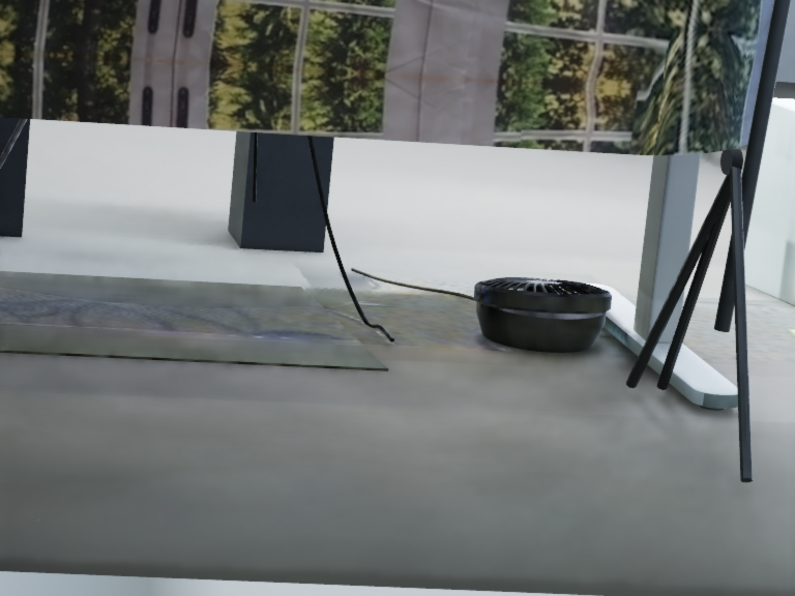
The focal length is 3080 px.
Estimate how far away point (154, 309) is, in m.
4.592
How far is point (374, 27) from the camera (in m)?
4.031
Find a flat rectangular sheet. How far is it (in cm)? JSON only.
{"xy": [151, 326], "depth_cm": 448.9}
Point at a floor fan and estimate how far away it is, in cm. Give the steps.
Position in the image: (500, 300)
Opposite edges: (476, 310), (605, 320)
Apparent span = √((605 − 476)² + (320 − 310)²) = 129 px
Actual span ≈ 19.4 cm
Distance from the camera = focal length × actual span ÷ apparent span = 3080 × 19.4 ÷ 129 = 463.2 cm
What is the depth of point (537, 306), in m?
4.547
